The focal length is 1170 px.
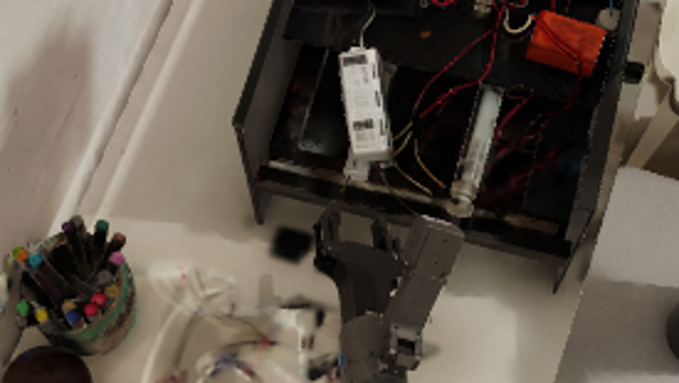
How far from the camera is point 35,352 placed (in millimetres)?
1226

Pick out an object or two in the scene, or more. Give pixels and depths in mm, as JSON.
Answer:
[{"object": "orange driver", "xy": [581, 43], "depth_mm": 1143}]

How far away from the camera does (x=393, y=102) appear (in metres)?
1.389

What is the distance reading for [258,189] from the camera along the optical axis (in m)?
1.256

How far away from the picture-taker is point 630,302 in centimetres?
180.5

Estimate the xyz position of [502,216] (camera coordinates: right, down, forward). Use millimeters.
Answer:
(169, 26, 1213)

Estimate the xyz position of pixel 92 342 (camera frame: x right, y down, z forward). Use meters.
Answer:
(-0.263, 0.160, 1.243)

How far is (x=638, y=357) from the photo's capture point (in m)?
1.772

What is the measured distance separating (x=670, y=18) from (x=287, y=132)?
2.734ft

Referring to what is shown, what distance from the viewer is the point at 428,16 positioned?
120.0cm

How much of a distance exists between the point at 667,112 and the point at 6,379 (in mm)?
1155

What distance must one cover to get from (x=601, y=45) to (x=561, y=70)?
0.160 ft

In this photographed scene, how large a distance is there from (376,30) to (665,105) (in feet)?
2.725

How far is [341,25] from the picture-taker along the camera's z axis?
1199mm

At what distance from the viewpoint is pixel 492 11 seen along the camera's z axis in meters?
1.201
